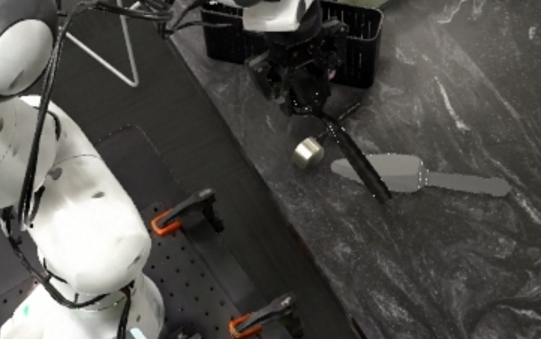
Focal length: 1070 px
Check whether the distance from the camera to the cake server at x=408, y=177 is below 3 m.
yes
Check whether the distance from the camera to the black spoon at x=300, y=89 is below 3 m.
yes
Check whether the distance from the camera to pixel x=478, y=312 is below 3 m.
yes
